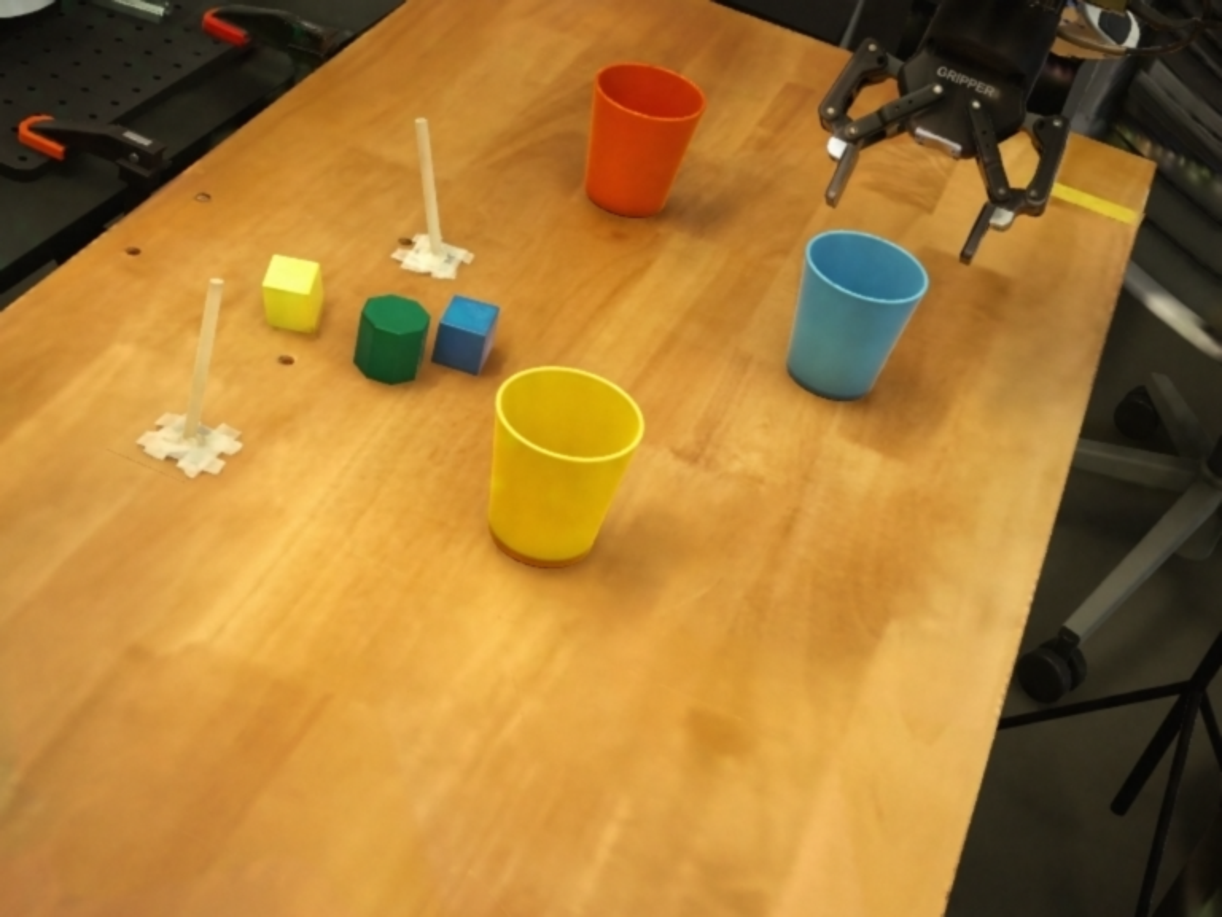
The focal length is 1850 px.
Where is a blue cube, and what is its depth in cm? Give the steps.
Pixel: (460, 322)
Edges: (456, 368), (475, 299)
Apparent span = √((475 − 456)² + (368 − 299)²) = 72 px
Physical span ≈ 4.4 cm
Distance from the camera = focal length × physical span ÷ apparent span = 1850 × 4.4 ÷ 72 = 113.1 cm
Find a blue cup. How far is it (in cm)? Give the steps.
Pixel: (828, 357)
Edges: (806, 389), (881, 239)
Apparent span = √((881 − 806)² + (389 − 239)²) = 168 px
Physical span ≈ 10.6 cm
Distance from the camera = focal length × physical span ÷ apparent span = 1850 × 10.6 ÷ 168 = 116.7 cm
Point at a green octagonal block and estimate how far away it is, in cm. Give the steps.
Pixel: (396, 338)
Edges: (383, 383), (399, 296)
Apparent span = √((399 − 383)² + (383 − 296)²) = 88 px
Physical span ≈ 5.2 cm
Distance from the camera = focal length × physical span ÷ apparent span = 1850 × 5.2 ÷ 88 = 109.3 cm
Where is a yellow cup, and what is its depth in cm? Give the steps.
Pixel: (583, 425)
Edges: (560, 568), (572, 369)
Apparent span = √((572 − 560)² + (568 − 369)²) = 199 px
Physical span ≈ 10.6 cm
Distance from the camera = focal length × physical span ÷ apparent span = 1850 × 10.6 ÷ 199 = 98.5 cm
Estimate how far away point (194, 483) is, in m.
0.977
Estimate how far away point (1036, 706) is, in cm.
212.2
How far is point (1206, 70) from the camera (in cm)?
185.9
